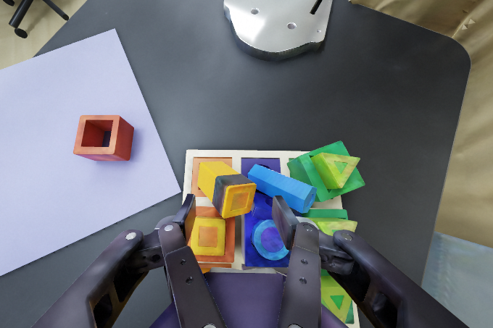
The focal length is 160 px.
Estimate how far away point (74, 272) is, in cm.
21.1
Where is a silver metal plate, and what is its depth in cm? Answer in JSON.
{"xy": [256, 6], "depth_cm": 28.7}
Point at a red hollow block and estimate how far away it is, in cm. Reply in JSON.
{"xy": [88, 133], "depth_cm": 22.1}
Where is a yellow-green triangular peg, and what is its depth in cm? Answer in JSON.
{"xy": [337, 175], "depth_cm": 16.0}
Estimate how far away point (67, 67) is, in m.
0.279
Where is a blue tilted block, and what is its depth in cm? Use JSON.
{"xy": [293, 188], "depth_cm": 16.9}
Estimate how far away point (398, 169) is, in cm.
24.0
